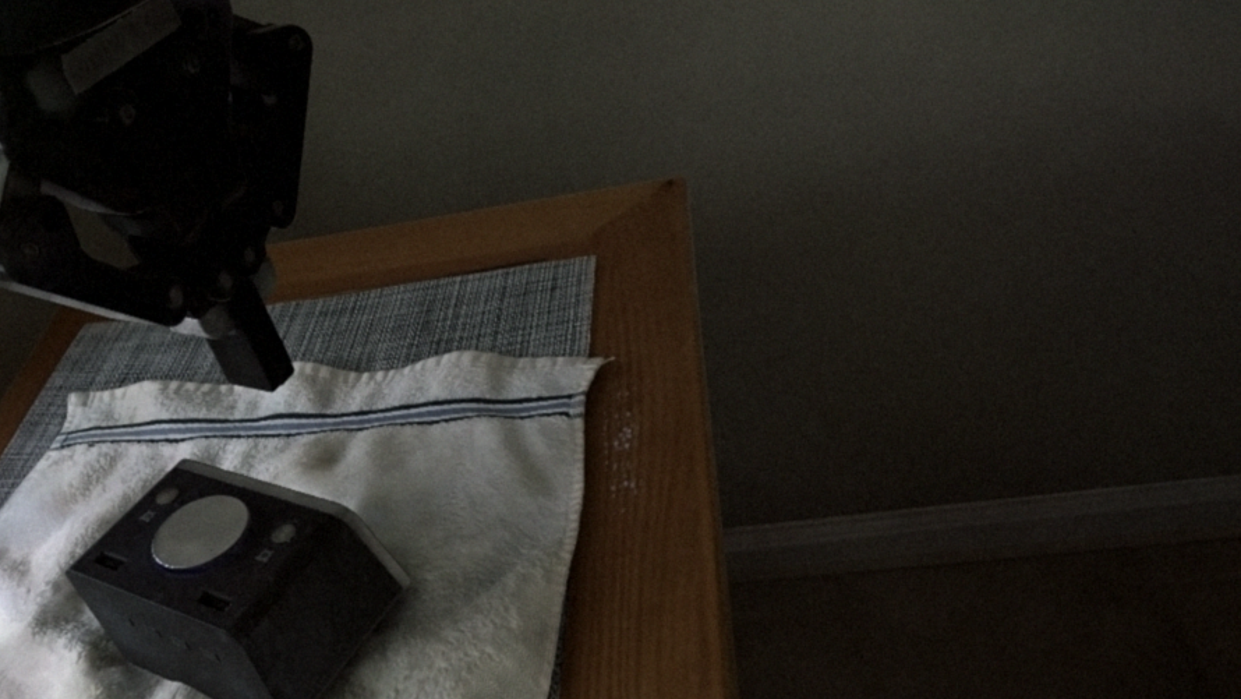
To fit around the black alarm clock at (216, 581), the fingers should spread 10.8 cm.
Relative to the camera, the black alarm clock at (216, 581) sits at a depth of 42.0 cm.
